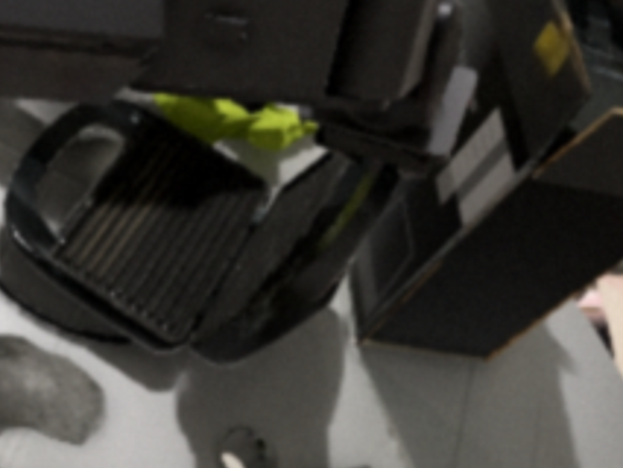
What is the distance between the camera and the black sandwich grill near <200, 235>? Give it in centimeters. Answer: 88.8
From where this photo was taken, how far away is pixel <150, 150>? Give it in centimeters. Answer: 91.9
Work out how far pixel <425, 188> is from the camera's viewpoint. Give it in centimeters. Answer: 88.1
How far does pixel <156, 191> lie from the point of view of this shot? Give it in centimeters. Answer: 89.5
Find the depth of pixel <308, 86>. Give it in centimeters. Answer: 51.4
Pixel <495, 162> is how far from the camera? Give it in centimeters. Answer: 78.9
